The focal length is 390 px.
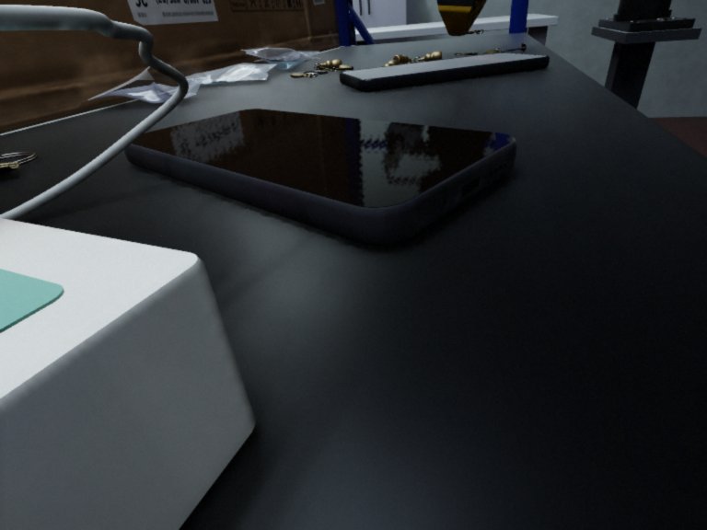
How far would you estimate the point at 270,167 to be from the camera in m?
0.12

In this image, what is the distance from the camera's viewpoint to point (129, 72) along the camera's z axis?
1.256 feet

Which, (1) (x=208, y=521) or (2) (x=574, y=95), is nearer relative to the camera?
(1) (x=208, y=521)

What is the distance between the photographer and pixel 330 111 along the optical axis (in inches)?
9.90

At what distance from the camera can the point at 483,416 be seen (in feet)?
0.18

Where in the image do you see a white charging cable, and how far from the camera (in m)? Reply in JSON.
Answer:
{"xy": [50, 15], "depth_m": 0.058}

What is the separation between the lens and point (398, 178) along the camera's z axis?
0.345ft

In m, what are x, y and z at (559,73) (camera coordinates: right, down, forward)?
(0.162, -0.151, 0.311)

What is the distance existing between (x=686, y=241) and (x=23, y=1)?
1.387 ft

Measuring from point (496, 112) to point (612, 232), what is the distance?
139 millimetres

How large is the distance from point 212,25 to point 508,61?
1.222ft

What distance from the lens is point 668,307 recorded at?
7.0cm

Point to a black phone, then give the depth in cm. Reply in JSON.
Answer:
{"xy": [384, 167], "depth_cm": 11.3}

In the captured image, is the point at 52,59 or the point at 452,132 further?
the point at 52,59

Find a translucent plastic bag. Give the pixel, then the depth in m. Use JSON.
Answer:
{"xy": [244, 70], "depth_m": 0.422}

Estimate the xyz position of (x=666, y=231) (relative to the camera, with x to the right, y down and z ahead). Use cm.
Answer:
(7.3, -0.8, 9.2)

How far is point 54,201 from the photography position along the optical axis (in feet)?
0.48

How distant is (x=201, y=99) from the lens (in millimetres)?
347

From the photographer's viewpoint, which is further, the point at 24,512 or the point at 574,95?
the point at 574,95

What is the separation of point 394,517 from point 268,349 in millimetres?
34
